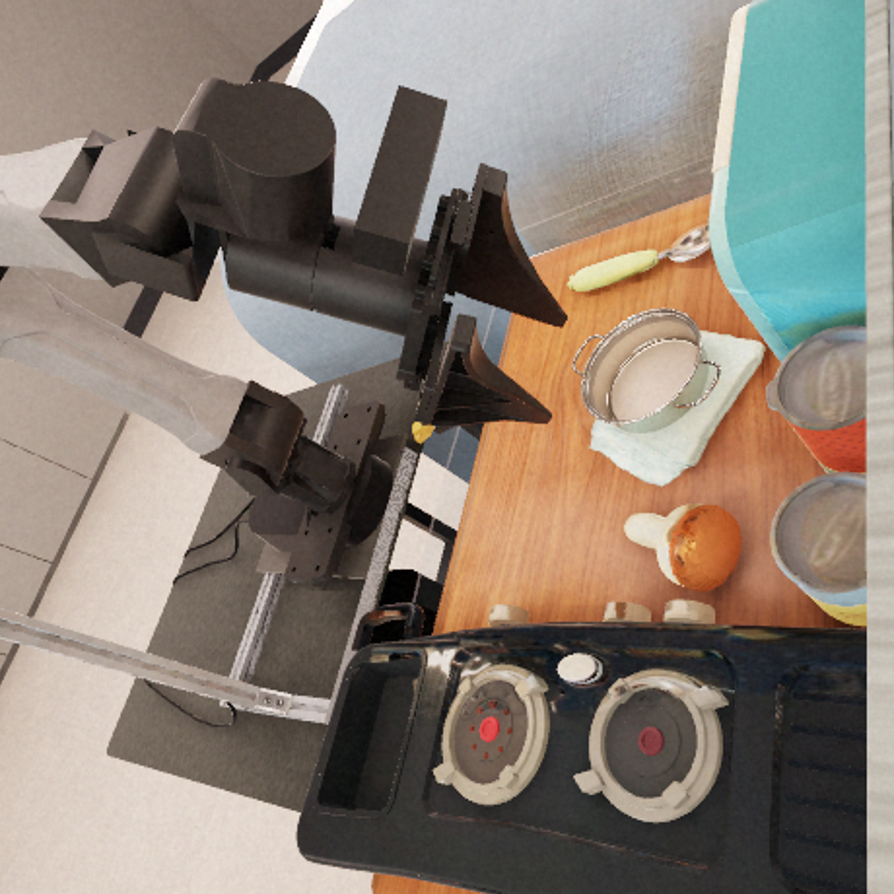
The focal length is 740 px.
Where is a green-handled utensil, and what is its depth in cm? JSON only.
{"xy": [618, 267], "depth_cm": 64.7}
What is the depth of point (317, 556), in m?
0.727
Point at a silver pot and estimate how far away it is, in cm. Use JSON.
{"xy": [661, 381], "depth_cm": 56.2}
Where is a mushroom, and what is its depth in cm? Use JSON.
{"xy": [706, 537], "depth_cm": 44.0}
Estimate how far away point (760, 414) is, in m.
0.504
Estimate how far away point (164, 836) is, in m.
1.869
